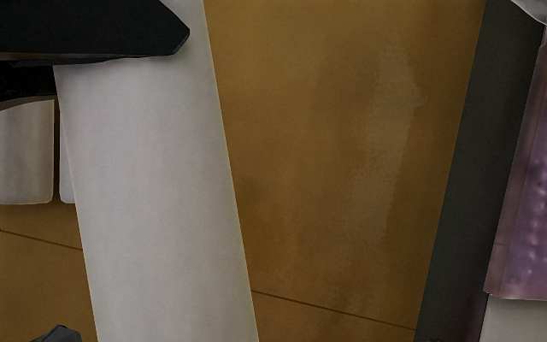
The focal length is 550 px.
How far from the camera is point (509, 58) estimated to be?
1.217 ft

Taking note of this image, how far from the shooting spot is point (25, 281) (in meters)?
0.41

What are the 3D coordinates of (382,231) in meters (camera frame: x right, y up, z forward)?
(0.085, -0.047, 0.425)

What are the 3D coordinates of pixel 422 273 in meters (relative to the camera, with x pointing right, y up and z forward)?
(0.116, -0.079, 0.426)

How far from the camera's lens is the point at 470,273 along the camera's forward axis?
35.4 cm

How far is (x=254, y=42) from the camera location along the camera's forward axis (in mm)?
425

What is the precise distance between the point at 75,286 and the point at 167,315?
247 millimetres

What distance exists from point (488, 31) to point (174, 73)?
0.31 meters

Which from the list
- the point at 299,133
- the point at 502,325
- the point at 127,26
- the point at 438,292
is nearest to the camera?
the point at 127,26

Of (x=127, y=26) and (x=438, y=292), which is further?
(x=438, y=292)

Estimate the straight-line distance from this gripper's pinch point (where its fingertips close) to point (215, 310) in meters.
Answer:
0.06

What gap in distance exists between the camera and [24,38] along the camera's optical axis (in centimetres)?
17.3

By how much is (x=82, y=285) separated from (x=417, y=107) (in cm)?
29.1

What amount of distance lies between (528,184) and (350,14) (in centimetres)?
19.9

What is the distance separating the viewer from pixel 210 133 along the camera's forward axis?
20.6cm

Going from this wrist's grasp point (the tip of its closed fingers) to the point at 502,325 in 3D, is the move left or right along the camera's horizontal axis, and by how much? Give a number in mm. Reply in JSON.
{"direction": "right", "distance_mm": 141}

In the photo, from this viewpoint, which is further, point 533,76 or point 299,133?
point 299,133

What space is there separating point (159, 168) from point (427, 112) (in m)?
0.29

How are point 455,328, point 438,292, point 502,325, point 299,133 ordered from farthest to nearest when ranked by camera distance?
point 299,133 → point 438,292 → point 455,328 → point 502,325

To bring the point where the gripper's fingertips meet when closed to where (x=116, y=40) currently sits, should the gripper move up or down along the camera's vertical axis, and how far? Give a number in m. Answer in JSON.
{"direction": "up", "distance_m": 0.084}

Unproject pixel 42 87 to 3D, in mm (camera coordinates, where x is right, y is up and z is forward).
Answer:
(-102, 37, 242)

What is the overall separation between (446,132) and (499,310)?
158mm

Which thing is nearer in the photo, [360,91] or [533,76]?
[533,76]

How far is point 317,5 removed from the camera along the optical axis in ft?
1.41

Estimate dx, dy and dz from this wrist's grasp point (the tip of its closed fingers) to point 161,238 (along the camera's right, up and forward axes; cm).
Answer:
(-3.3, 1.6, 5.4)

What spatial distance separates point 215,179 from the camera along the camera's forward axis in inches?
8.05

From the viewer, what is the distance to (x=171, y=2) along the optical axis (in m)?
0.20
